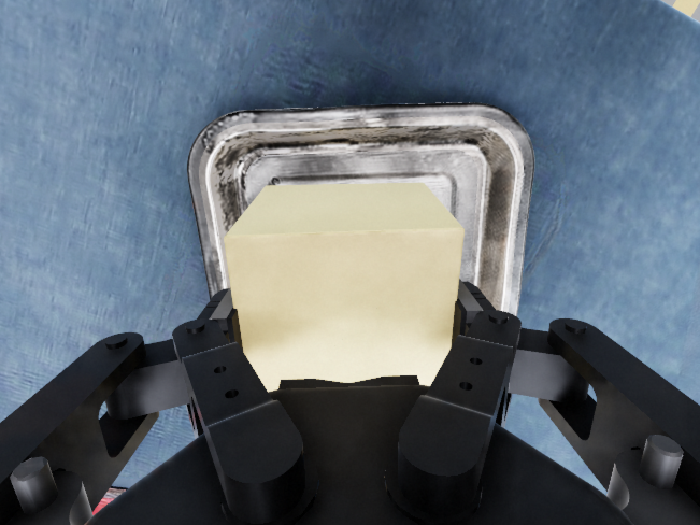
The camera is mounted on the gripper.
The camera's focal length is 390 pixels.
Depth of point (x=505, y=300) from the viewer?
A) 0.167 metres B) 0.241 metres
B)

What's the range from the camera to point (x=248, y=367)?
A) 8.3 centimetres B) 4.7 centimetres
A)

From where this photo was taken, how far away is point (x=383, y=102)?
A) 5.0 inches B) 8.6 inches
B)

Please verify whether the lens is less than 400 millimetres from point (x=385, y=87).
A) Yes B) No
A)

